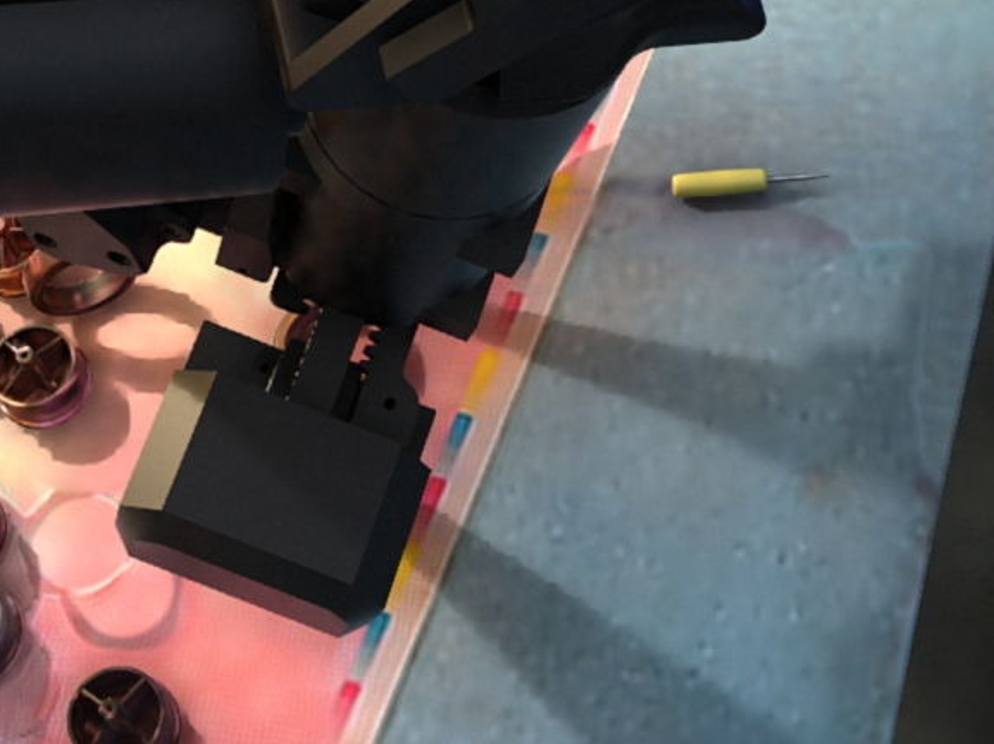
**Question:** Tell me how far into the scene the spoked hub @ 54,384 sits, measured from the camera. Give it in millimetres. Tell me briefly.
**Answer:** Roughly 517mm from the viewpoint.

**Question:** Does the width of the spoked hub @ 54,384 exceed 60mm? Write 1 for yes and 0 for no.
**Answer:** 0

